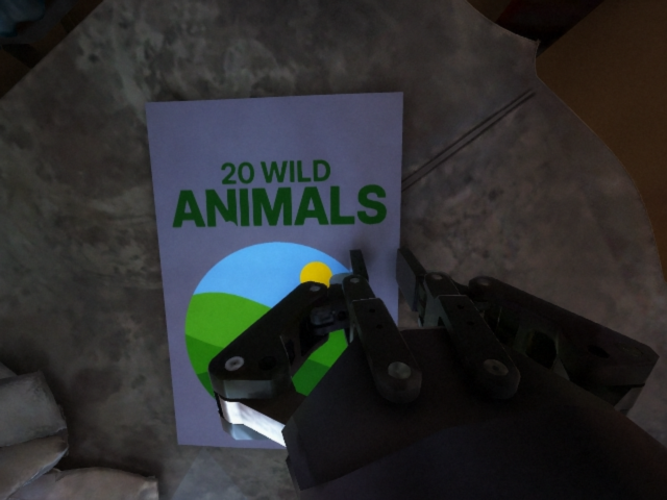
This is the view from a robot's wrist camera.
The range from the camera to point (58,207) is 184 mm.
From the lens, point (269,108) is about 164 mm away.
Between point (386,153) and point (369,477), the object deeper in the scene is point (386,153).
